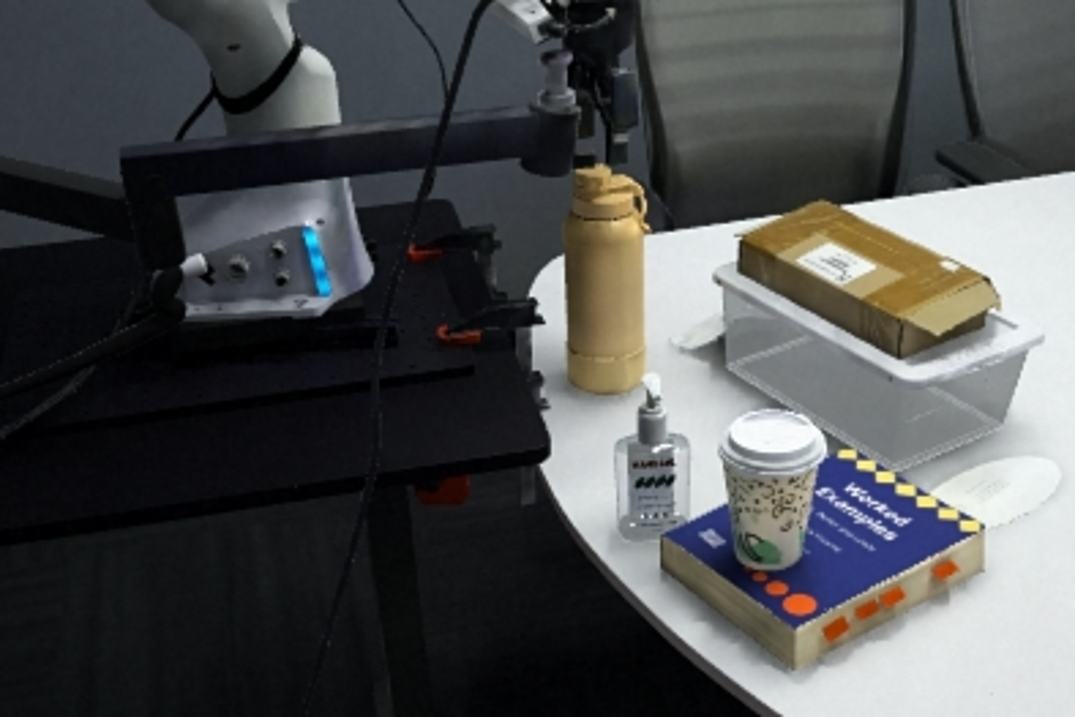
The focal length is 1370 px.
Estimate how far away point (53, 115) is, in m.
2.67
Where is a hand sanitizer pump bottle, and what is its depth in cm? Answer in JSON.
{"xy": [653, 462], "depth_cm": 128.4}
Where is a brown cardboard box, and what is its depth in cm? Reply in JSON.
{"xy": [852, 268], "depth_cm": 145.7}
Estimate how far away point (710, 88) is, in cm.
238.1
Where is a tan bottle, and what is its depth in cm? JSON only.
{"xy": [596, 279], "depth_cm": 150.6}
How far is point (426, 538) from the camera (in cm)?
261.9
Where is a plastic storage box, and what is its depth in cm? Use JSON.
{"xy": [915, 421], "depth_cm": 139.4}
